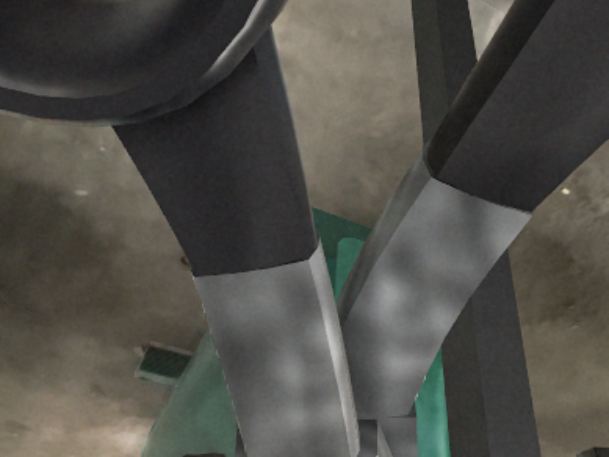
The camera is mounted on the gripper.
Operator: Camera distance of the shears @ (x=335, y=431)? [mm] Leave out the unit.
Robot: 87
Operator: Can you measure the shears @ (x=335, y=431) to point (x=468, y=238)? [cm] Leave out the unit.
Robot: 2.3
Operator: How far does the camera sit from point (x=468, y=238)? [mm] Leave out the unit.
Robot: 78
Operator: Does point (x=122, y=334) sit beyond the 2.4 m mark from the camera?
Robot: no
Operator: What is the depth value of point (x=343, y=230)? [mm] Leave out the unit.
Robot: 1502
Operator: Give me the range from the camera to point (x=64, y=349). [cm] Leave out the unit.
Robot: 191.6
